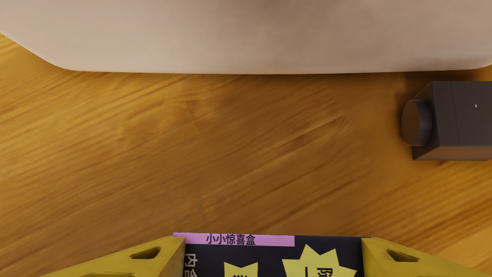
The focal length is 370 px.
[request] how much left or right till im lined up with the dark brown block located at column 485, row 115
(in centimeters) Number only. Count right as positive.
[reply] 9.1
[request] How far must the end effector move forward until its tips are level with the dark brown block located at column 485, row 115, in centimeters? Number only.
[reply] 7.8
